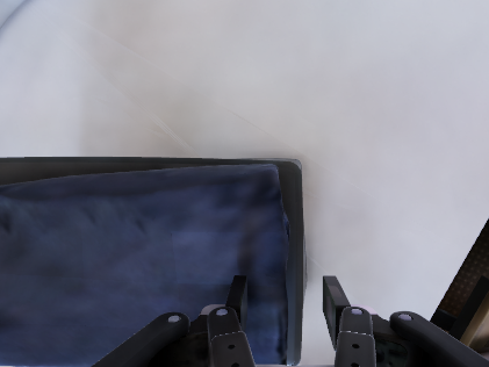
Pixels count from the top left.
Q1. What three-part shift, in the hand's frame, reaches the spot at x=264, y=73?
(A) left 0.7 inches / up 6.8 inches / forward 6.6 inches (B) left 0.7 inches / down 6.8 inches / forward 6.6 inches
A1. A

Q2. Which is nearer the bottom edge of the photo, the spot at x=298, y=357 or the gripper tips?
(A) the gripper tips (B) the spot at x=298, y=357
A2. B

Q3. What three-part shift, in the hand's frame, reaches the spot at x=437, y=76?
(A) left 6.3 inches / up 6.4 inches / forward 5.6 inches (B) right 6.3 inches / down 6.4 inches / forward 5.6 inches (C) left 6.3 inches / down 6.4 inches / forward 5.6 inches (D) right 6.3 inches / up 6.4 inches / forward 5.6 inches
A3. D

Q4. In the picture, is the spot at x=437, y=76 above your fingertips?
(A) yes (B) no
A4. A

